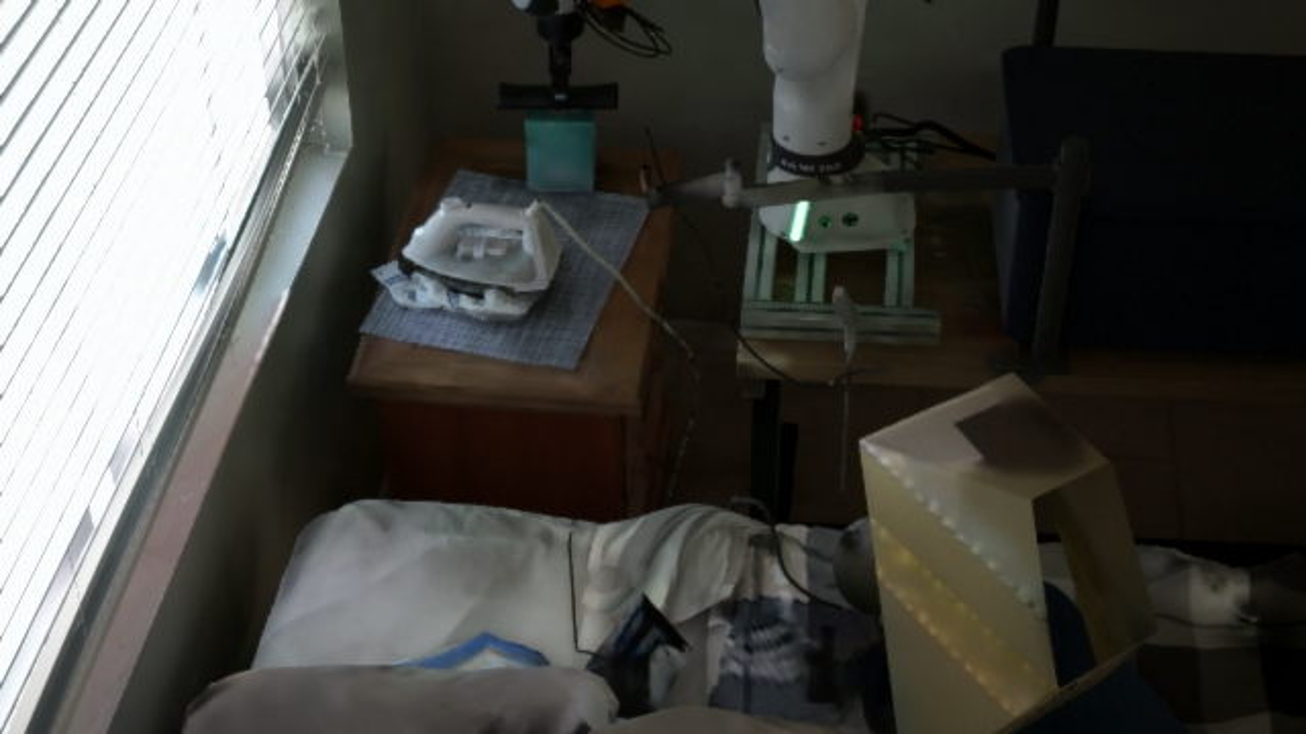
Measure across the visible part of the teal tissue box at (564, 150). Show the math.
Real size ≈ 10.9 cm
Endpoints: (526, 150), (595, 150)
Size in the image = 595 - 526 = 69 px
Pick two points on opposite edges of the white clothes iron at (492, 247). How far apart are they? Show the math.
Real size ≈ 24.0 cm
Endpoints: (402, 250), (560, 246)
Size in the image = √((560 - 402)² + (250 - 246)²) = 158 px
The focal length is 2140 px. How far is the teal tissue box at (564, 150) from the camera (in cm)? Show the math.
Depth = focal length × real size / size in the image = 2140 × 10.9 / 69 = 338.1 cm
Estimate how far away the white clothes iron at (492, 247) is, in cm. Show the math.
Depth = focal length × real size / size in the image = 2140 × 24.0 / 158 = 325.1 cm
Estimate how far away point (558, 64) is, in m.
3.257
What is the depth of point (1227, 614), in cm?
264.9
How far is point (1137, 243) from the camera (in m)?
2.805
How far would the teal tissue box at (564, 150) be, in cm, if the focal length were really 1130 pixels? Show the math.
Depth = focal length × real size / size in the image = 1130 × 10.9 / 69 = 178.5 cm
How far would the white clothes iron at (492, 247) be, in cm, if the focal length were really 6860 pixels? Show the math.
Depth = focal length × real size / size in the image = 6860 × 24.0 / 158 = 1042.0 cm
